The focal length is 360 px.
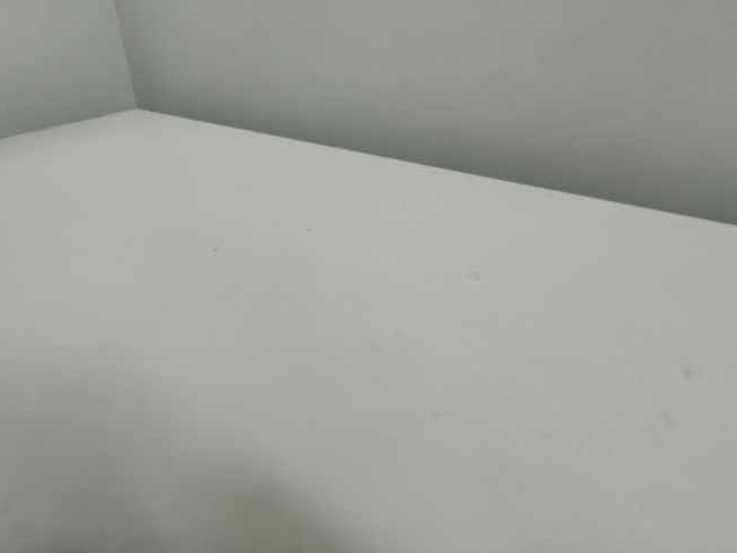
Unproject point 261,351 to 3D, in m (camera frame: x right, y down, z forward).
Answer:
(-0.049, 0.030, 0.145)

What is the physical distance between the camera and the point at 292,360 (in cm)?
14.5

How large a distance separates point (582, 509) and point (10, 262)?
26.8cm

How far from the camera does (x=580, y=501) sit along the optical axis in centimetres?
12.8

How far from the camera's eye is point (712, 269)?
0.836 feet

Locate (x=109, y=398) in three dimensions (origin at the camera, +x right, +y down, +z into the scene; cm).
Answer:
(-9.7, 4.4, 11.5)

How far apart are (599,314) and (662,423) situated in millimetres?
57

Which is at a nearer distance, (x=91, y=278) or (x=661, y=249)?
(x=91, y=278)

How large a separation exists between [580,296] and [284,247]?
15.8 cm

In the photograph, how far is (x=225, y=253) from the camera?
194mm

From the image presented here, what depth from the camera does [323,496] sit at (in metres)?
0.110

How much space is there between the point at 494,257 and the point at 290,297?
126mm

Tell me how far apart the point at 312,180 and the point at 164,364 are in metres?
0.202

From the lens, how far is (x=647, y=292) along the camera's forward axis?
0.224 meters

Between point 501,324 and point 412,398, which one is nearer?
point 412,398

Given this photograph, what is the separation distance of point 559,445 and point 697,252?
20.0 centimetres

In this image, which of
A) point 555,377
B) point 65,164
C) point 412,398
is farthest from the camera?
point 65,164

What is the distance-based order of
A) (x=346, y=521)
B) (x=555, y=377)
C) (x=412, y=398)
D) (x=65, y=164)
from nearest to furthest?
(x=346, y=521)
(x=412, y=398)
(x=555, y=377)
(x=65, y=164)

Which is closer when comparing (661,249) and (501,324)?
(501,324)

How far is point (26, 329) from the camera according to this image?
12.9 cm

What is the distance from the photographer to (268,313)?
0.535 feet

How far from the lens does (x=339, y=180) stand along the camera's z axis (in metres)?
0.298

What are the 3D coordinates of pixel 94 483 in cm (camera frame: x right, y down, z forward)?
(-8.4, 6.1, 9.6)
